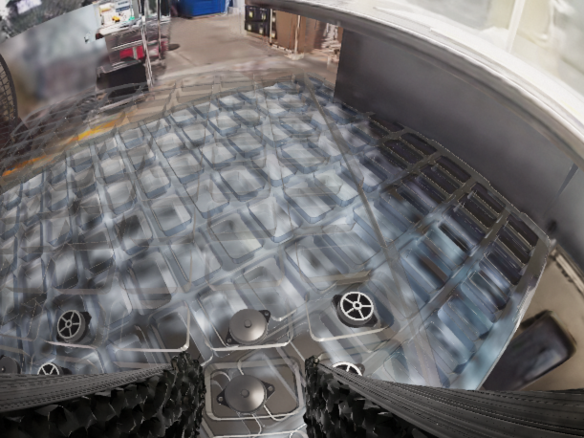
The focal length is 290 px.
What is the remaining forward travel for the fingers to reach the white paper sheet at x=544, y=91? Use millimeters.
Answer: 34 mm
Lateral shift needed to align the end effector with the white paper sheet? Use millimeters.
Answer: 179 mm right
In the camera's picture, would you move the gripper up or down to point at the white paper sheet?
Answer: up
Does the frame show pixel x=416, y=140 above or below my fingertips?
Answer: above
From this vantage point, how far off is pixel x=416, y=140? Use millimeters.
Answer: 296 mm
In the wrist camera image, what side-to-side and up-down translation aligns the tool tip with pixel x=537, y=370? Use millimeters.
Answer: 379 mm right / 159 mm down
